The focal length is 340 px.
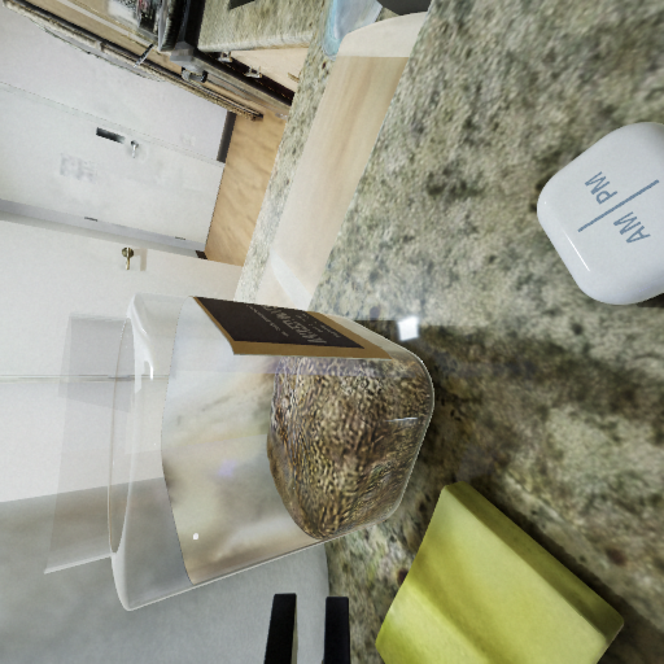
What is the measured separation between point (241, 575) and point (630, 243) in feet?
0.886

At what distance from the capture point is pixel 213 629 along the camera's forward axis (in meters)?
0.205

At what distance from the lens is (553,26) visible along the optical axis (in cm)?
15.7

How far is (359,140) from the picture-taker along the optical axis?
415mm

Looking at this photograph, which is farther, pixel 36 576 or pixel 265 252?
pixel 265 252

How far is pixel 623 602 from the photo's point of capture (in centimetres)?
12.3

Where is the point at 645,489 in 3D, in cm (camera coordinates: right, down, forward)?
(11.1, 5.6, 12.1)

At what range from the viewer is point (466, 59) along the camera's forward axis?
0.194m

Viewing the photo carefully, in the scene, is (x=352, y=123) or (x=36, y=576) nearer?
(x=36, y=576)

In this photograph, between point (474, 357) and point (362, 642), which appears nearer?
point (474, 357)

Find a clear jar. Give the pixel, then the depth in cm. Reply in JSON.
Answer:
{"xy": [187, 426], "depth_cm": 11.3}

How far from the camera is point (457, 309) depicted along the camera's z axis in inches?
7.38

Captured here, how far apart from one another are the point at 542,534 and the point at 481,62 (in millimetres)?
237

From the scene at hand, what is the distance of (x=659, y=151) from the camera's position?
0.355ft

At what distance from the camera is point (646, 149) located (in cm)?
11.0

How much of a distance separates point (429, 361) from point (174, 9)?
1775 millimetres

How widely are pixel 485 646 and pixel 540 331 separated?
0.447ft

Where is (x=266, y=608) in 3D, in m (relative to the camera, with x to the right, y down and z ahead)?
(-0.043, 0.184, 0.226)
